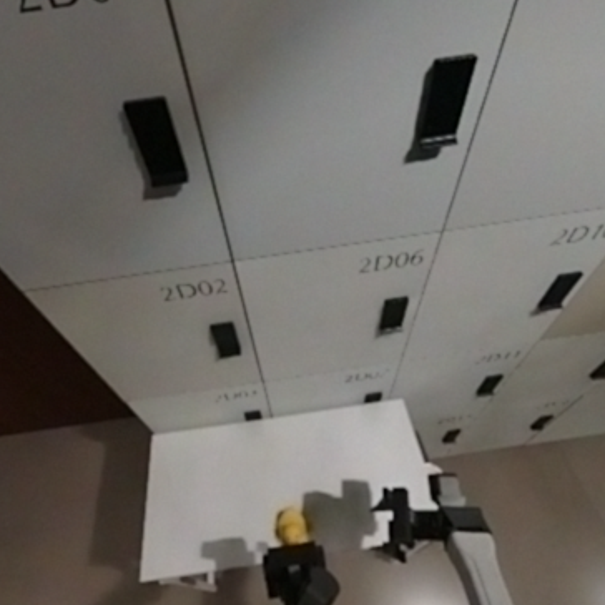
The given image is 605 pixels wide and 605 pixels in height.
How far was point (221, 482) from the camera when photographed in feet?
3.369

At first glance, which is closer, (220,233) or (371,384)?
(220,233)

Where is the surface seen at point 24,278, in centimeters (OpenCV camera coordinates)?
(-48.4, -2.8, 63.9)

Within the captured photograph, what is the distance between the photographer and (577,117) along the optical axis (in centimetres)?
60.4

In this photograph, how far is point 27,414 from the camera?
1.791 metres

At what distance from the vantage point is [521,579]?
144.8 cm

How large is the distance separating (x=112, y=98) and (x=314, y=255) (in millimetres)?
377

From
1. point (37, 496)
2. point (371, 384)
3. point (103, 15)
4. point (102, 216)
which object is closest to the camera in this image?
point (103, 15)

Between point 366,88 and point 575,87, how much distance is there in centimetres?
29.0

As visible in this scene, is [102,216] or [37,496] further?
[37,496]

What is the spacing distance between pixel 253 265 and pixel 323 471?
2.204 feet

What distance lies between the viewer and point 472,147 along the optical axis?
1.998 feet

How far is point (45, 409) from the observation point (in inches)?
70.22

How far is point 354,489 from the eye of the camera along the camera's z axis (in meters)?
1.008

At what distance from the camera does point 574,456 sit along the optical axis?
5.846 feet

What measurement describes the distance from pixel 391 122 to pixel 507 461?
179.8cm

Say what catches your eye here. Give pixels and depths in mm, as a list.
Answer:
- locker door (155, 351): 841 mm

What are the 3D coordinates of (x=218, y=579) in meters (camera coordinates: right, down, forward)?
(-0.366, 1.202, 1.456)
